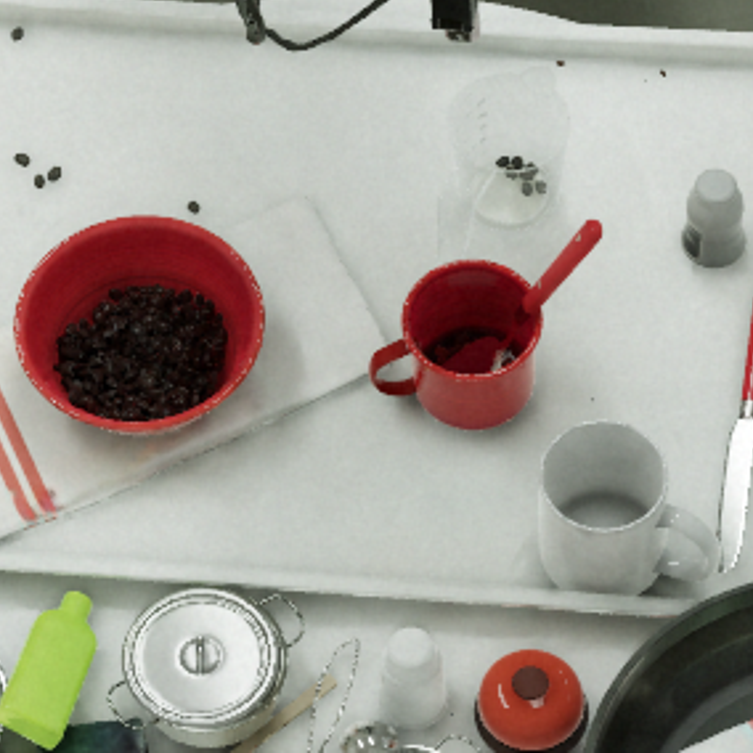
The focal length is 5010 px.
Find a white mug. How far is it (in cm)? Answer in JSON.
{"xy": [605, 518], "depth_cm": 320.9}
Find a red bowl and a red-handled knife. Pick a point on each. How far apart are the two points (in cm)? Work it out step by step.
Red bowl: pixel (157, 250), depth ≈ 331.4 cm
Red-handled knife: pixel (733, 505), depth ≈ 320.9 cm
Gap across the image ≈ 39.9 cm
Depth gap = 331.4 − 320.9 = 10.5 cm
Straight-line distance = √(gap across the image² + depth gap²) = √(39.9² + 10.5²) = 41.3 cm
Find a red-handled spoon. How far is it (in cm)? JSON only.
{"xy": [481, 361], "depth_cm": 326.3}
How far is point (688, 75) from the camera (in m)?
3.397
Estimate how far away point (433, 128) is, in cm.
339.3
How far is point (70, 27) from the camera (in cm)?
346.3
